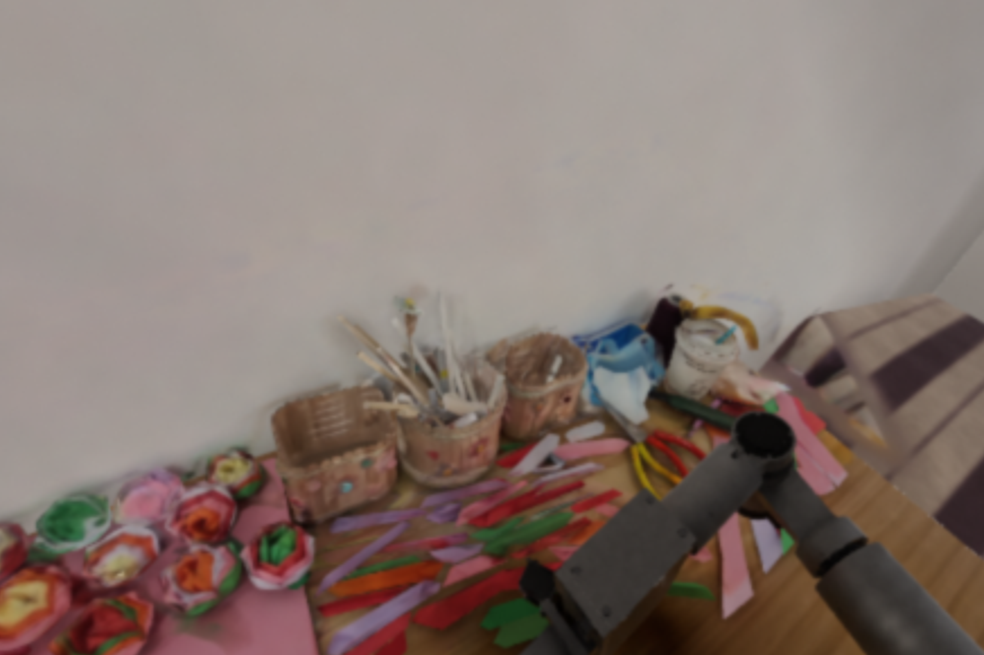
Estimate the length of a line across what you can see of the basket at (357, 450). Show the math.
Physical size: about 12.3 cm
Edge pixels: (315, 395), (358, 508)
Size in pixels = sqrt((358 - 315)^2 + (508 - 395)^2) = 121 px
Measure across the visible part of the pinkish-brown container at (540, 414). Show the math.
Physical size: about 13.3 cm
Edge pixels: (541, 435), (549, 332)
Size in pixels = sqrt((549 - 541)^2 + (435 - 332)^2) = 103 px
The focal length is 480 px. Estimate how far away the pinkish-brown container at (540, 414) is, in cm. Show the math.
Depth = focal length * physical size / size in pixels = 480 * 13.3 / 103 = 62.0 cm
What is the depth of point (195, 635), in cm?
37.8
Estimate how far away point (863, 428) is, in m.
1.043
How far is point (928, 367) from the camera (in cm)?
123.2
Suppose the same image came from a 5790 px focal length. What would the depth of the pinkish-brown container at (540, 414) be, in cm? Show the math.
Depth = focal length * physical size / size in pixels = 5790 * 13.3 / 103 = 747.6 cm
